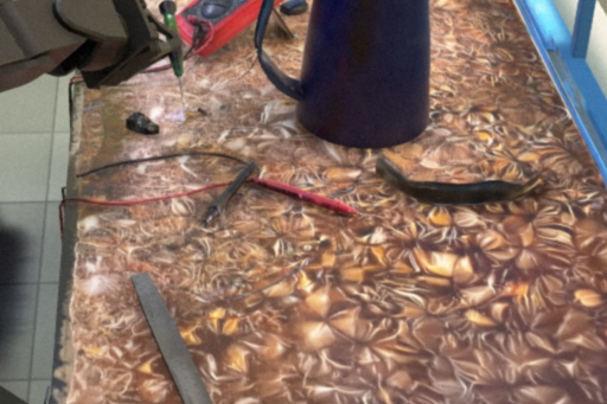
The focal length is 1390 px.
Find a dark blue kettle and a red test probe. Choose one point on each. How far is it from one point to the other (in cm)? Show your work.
Dark blue kettle: pixel (342, 79), depth ≈ 160.1 cm
Red test probe: pixel (312, 198), depth ≈ 153.0 cm
Gap across the image ≈ 13.6 cm
Depth gap = 160.1 − 153.0 = 7.1 cm
Total distance = √(gap across the image² + depth gap²) = √(13.6² + 7.1²) = 15.3 cm
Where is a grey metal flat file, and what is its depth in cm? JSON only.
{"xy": [159, 322], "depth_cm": 135.0}
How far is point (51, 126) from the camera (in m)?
3.52
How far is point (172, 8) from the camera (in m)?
1.52
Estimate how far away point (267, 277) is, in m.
1.43
